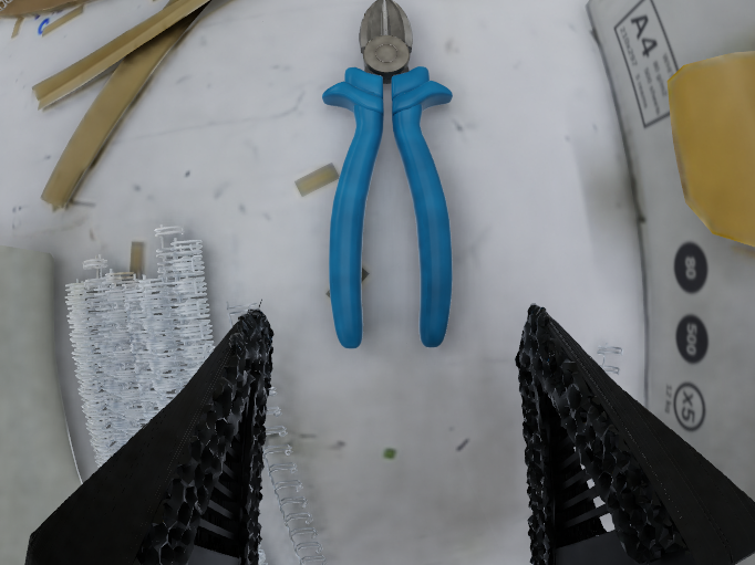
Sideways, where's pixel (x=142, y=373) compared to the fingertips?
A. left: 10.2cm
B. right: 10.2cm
A.
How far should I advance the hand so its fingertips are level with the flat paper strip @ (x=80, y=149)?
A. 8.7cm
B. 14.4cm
A.
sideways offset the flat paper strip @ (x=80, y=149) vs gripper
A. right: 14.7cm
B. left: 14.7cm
B.
